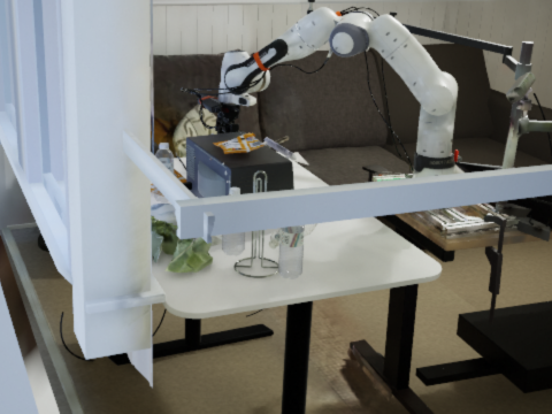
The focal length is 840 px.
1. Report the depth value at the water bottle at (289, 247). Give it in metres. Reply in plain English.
The depth of the water bottle at (289, 247) is 2.19 metres.
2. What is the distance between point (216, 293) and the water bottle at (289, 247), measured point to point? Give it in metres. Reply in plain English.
The real-world distance between point (216, 293) and the water bottle at (289, 247) is approximately 0.23 metres.
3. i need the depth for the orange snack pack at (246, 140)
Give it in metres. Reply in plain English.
The picture puts the orange snack pack at (246, 140) at a depth of 2.57 metres.
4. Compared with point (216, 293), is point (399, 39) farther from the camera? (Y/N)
Y.
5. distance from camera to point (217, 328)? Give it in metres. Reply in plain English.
In this image, the depth of point (217, 328) is roughly 3.47 metres.
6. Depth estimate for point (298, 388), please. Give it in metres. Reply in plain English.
Relative to the camera, point (298, 388) sits at a depth of 2.37 metres.
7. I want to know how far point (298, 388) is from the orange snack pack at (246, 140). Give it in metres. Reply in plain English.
The distance separating point (298, 388) and the orange snack pack at (246, 140) is roughly 0.76 metres.
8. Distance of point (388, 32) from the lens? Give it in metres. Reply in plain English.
The camera sees point (388, 32) at a depth of 2.55 metres.
